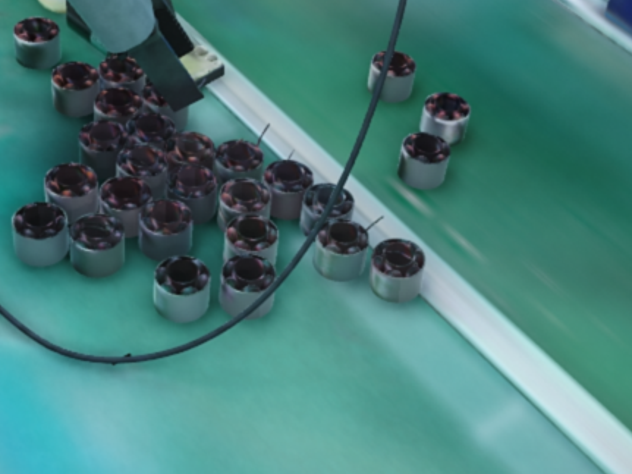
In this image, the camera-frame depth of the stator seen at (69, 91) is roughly 108.3 cm.
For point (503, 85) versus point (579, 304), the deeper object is point (503, 85).
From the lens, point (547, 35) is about 128.8 cm away.
